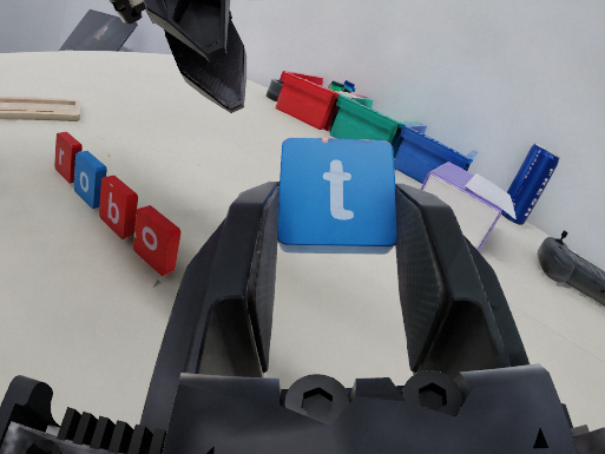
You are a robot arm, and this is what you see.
Prompt: Which is at less depth: the wooden tray at x=1, y=109 or the dark grey remote controller at x=560, y=268?
Response: the wooden tray

Prompt: Compute the depth of point x=427, y=64 in camera coordinates. Report lengths in meters.
Response: 0.665 m

Prompt: Of the red bin at x=315, y=112 and point x=447, y=258, which one is farther from the camera?
Response: the red bin at x=315, y=112

Prompt: Which of these is closer to the viewer: point x=382, y=27 or the blue drink can at x=537, y=169?
Response: the blue drink can at x=537, y=169

Prompt: Work out how far point x=89, y=1 is from the camera's viewpoint. Report lengths in meters.
Response: 1.144 m

